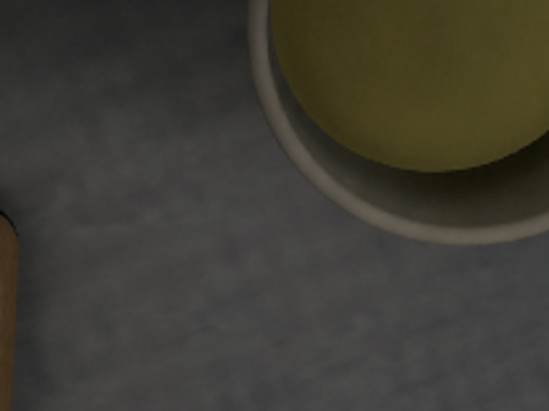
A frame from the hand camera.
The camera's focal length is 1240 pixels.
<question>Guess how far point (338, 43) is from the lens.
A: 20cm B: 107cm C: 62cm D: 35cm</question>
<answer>A</answer>
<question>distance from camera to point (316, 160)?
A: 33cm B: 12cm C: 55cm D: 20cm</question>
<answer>D</answer>
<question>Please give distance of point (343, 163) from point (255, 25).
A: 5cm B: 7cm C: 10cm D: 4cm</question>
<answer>D</answer>
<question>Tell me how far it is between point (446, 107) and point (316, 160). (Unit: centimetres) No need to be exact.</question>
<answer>2cm</answer>
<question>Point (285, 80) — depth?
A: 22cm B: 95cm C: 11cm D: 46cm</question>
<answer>A</answer>
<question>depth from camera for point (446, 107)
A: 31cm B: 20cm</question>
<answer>B</answer>
